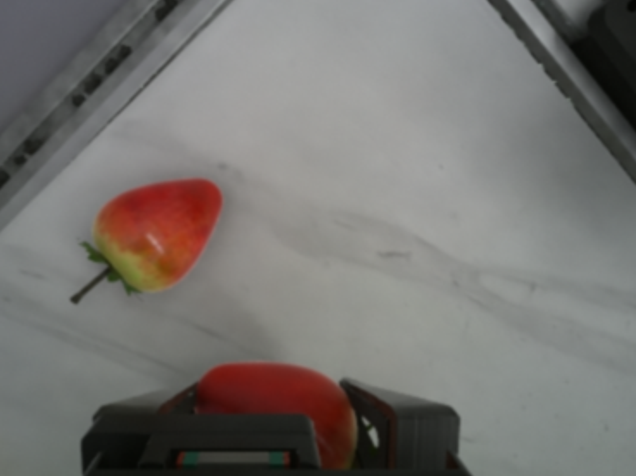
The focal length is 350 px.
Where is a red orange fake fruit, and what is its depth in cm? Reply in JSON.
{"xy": [174, 211], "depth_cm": 17.0}
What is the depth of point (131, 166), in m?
0.217
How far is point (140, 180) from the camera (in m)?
0.218
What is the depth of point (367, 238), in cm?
21.9
